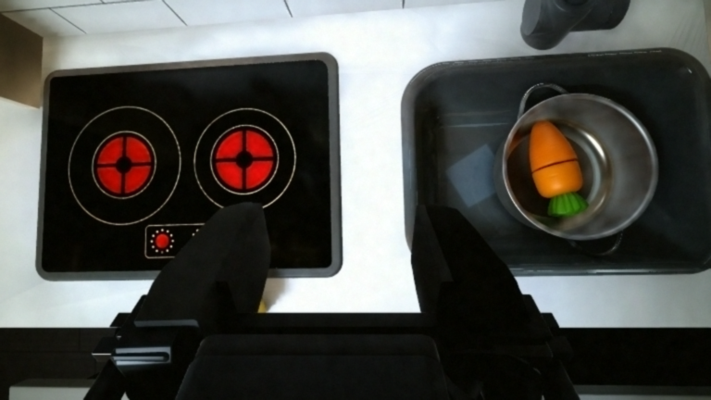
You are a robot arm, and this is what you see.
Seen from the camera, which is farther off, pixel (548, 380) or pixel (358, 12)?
Pixel (358, 12)
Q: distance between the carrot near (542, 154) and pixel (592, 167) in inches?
2.7 inches
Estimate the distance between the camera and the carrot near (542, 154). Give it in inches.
11.7 inches
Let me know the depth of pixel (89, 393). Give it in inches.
2.5 inches
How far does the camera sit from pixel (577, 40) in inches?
10.9 inches
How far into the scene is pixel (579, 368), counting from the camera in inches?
30.3 inches
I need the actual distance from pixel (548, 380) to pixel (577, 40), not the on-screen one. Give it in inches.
12.1 inches
